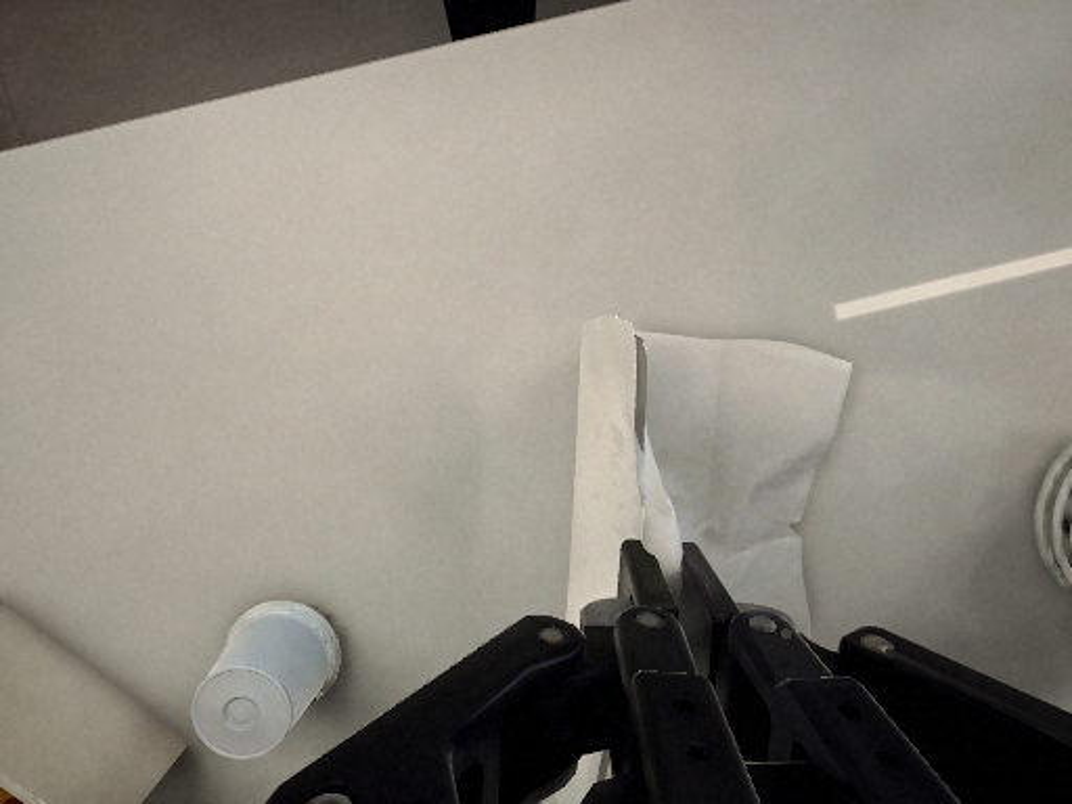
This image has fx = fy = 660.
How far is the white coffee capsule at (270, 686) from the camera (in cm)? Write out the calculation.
Physical size ~ 4.0 cm
Edges: (226, 646), (301, 713)
Size in the image = sqrt((301 - 226)**2 + (713 - 646)**2) = 101 px
Distance from the camera = focal length * physical size / size in the image = 660 * 4.0 / 101 = 26.1 cm
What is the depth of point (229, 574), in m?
0.291
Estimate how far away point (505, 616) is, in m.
0.297
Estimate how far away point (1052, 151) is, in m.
0.280
